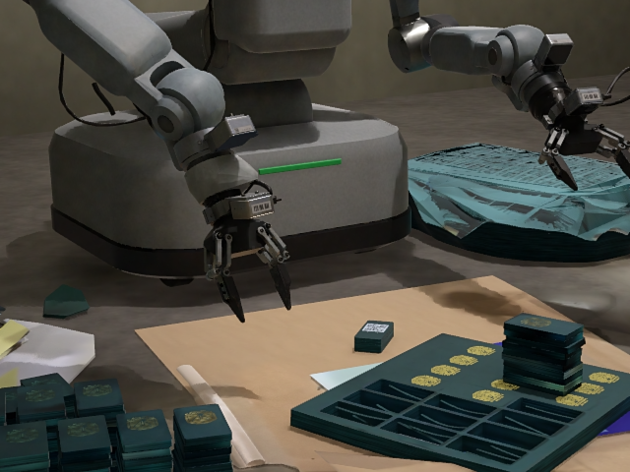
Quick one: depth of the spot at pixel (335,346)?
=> 1.71 m
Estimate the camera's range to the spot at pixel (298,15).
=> 1.87 m
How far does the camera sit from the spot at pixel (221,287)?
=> 1.46 m
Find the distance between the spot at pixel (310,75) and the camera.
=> 2.01 m
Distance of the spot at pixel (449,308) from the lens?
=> 1.87 m
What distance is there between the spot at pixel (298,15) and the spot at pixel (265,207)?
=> 0.53 m
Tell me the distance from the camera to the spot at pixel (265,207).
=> 1.44 m
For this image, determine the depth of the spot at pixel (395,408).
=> 1.45 m
